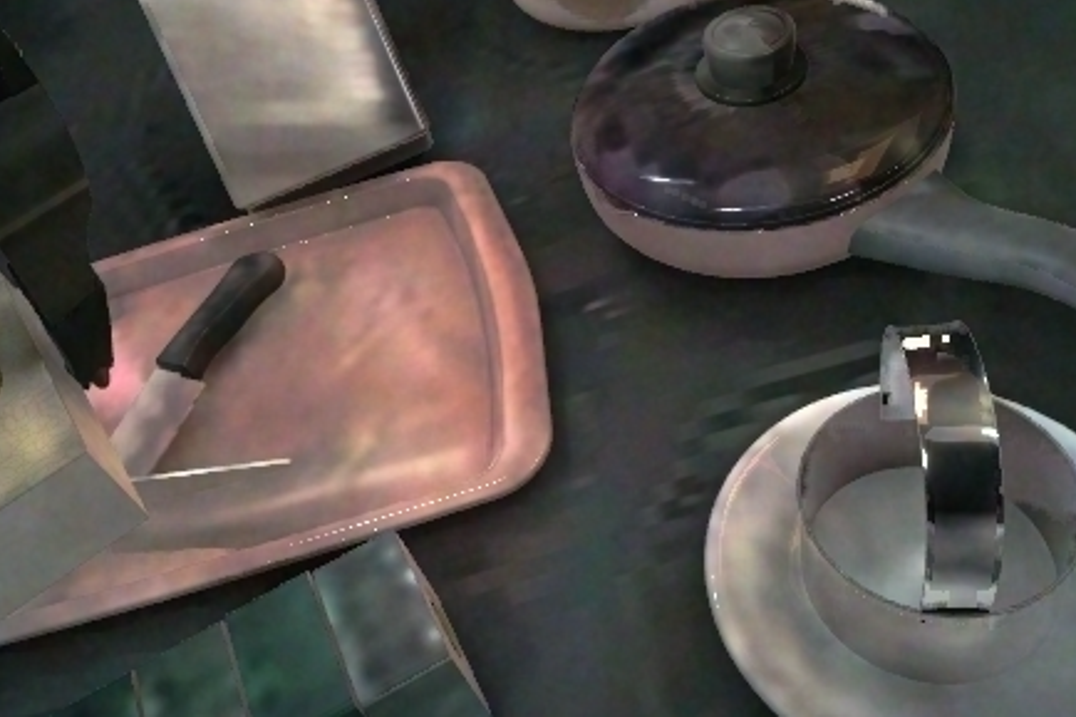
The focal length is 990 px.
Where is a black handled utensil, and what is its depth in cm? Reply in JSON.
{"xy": [169, 487], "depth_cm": 28.1}
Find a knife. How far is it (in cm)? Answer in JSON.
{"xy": [239, 286], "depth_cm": 34.0}
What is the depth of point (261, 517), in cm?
28.8
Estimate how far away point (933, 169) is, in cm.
28.0
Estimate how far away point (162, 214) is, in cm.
40.6
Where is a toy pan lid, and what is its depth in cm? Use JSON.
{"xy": [683, 117], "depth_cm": 29.4}
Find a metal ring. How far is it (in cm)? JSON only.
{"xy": [926, 363], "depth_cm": 17.9}
